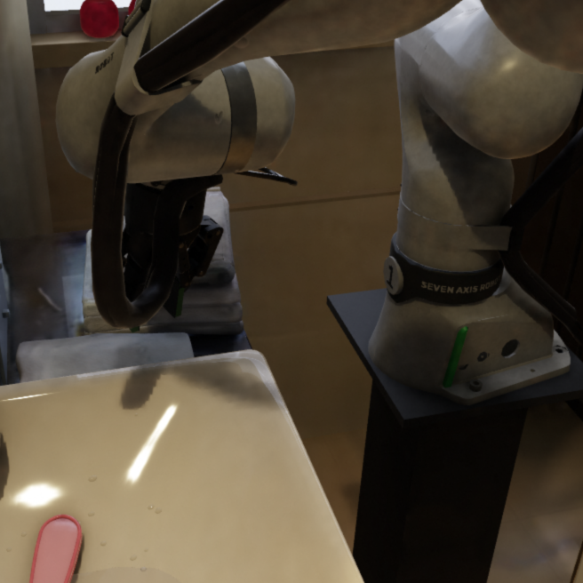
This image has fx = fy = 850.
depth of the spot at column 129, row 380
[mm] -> 734 millimeters.
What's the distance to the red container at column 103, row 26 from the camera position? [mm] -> 1287 millimeters.
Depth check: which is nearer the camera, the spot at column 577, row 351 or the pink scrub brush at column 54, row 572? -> The pink scrub brush at column 54, row 572.
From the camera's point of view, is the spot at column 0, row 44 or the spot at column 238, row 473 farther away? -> The spot at column 0, row 44.
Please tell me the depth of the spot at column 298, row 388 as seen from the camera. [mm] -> 1798 millimeters.
